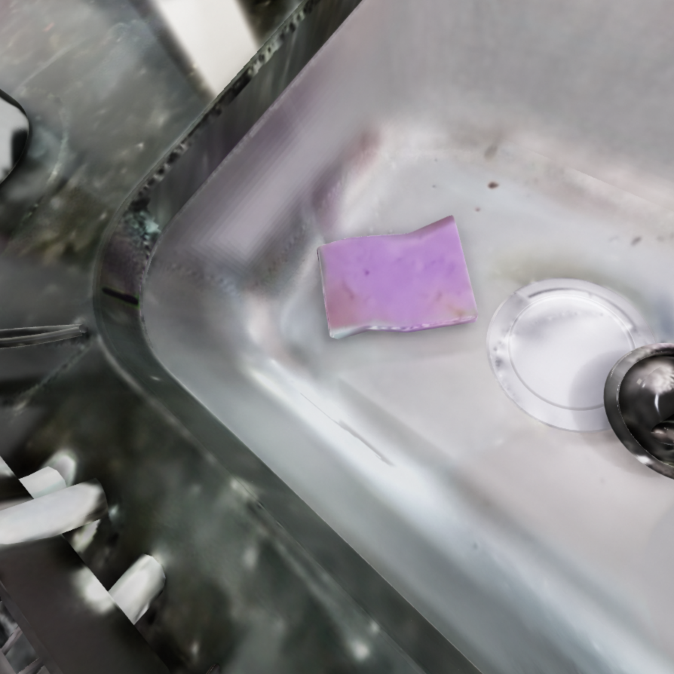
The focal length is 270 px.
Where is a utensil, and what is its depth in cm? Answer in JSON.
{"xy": [20, 521], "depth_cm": 6.8}
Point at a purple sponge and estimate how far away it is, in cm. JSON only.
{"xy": [424, 292], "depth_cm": 19.4}
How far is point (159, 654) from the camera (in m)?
0.08
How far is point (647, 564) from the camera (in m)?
0.16
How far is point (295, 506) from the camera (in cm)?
9.3
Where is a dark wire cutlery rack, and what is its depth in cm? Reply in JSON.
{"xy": [47, 592], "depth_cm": 6.2}
